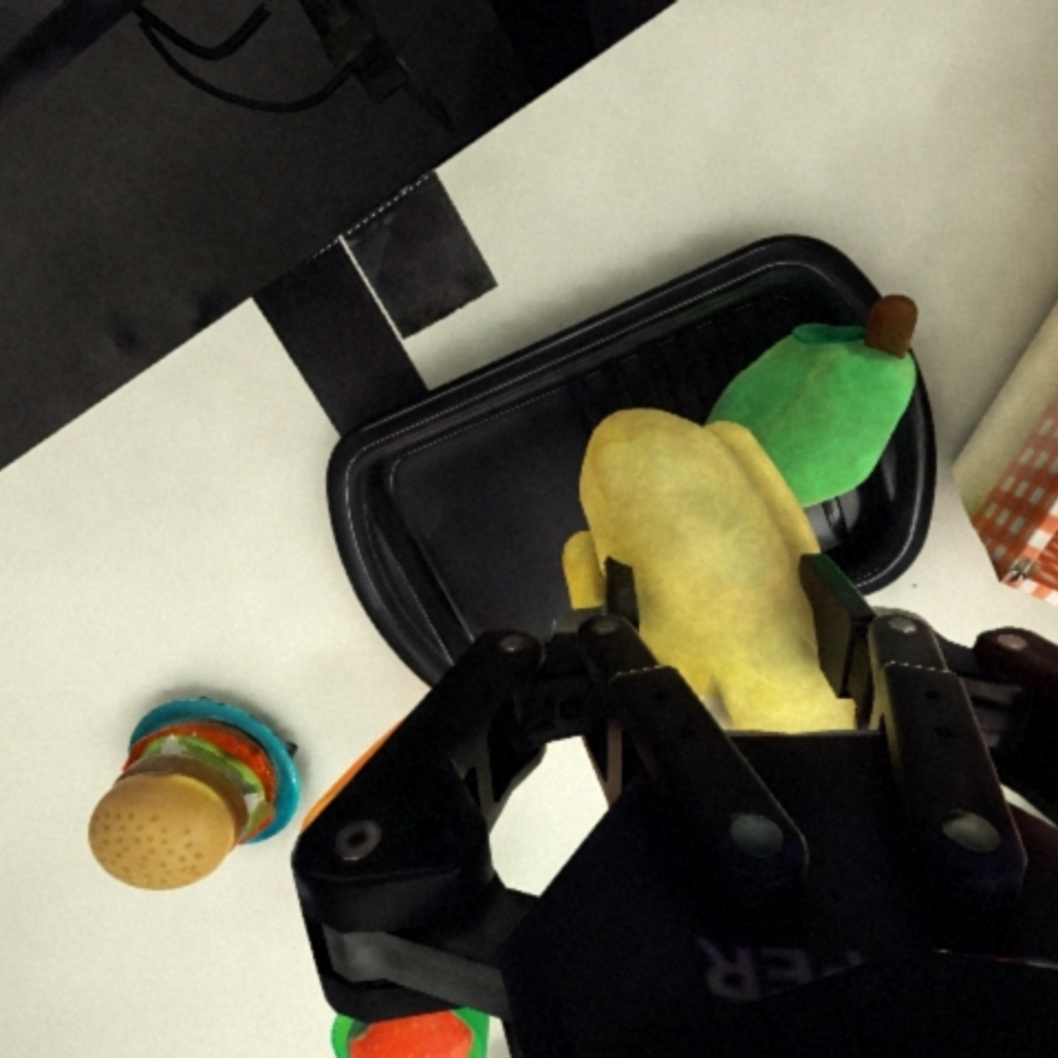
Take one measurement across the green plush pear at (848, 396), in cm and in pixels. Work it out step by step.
True span ≈ 4.8 cm
Edges: (780, 341), (892, 432)
Apparent span = √((892 - 780)² + (432 - 341)²) = 144 px
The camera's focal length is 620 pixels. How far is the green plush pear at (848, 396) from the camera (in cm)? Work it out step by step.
Depth = focal length · true span / apparent span = 620 · 4.8 / 144 = 20.7 cm
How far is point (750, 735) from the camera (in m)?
0.100
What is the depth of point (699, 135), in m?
0.244
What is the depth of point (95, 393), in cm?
111.1
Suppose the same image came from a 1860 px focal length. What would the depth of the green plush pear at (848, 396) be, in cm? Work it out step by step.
Depth = focal length · true span / apparent span = 1860 · 4.8 / 144 = 62.0 cm
